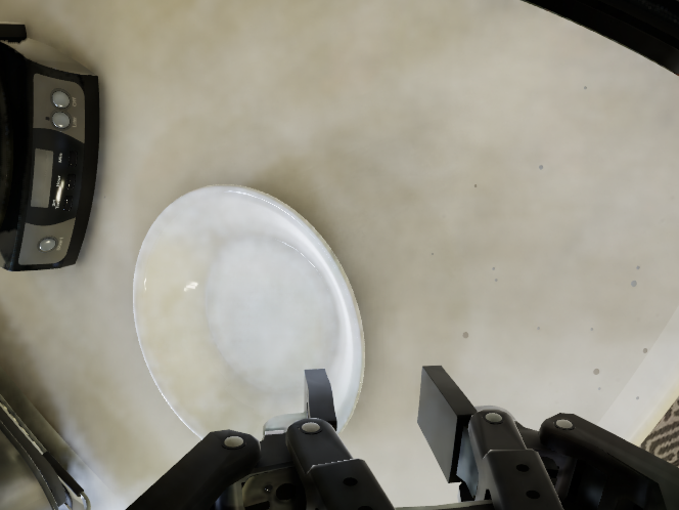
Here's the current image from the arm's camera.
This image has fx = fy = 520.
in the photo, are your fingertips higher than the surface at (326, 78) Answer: No
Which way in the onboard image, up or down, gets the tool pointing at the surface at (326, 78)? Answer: Up
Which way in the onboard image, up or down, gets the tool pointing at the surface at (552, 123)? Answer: Up
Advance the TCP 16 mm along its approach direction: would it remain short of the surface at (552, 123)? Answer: Yes
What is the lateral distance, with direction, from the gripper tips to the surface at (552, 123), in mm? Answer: 72 mm to the right
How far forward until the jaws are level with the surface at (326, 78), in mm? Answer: About 83 mm
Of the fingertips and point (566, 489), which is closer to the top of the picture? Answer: The fingertips
